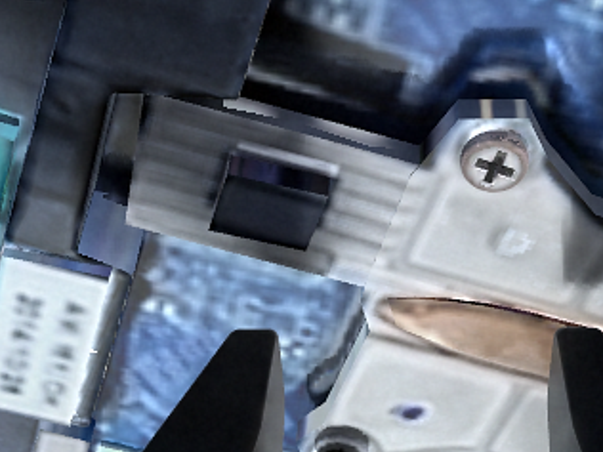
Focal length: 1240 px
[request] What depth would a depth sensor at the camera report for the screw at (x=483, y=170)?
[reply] 11.0 cm.
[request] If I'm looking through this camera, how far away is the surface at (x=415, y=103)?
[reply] 11.8 cm.
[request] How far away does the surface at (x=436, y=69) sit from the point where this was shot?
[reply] 11.5 cm.
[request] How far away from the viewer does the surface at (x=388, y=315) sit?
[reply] 12.5 cm.
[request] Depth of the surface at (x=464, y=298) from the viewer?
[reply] 12.2 cm.
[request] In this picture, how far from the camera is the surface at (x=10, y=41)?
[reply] 11.7 cm.
